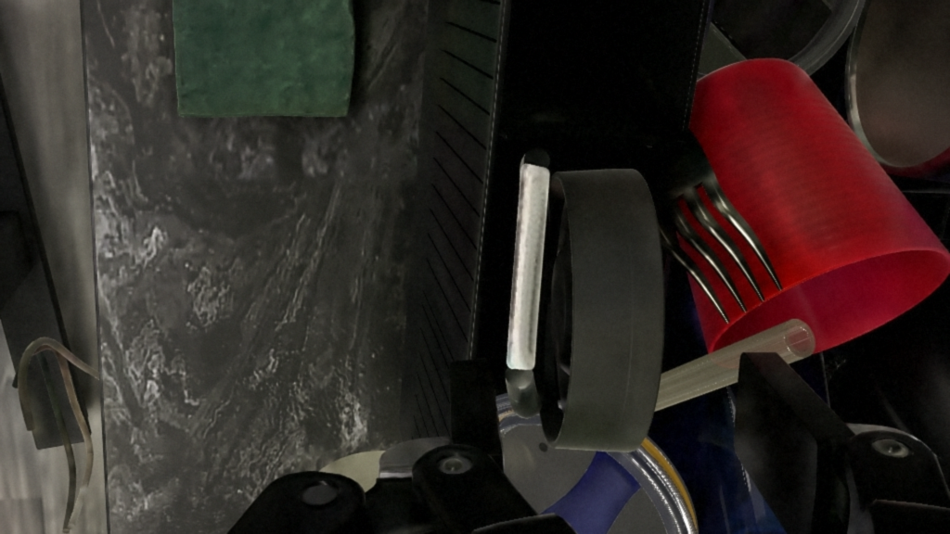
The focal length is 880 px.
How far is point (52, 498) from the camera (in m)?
1.335
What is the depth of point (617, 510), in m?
0.280
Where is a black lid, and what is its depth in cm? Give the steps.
Location: (609, 382)
Opposite edges: (578, 449), (598, 169)
Span in the image = √((598 - 578)² + (449 - 169)²) = 281 px
True span ≈ 7.4 cm
Distance from the camera = focal length · true span / span in the image = 880 · 7.4 / 281 = 23.2 cm
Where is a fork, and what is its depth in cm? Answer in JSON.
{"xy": [664, 171], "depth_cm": 25.5}
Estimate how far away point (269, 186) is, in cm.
39.7
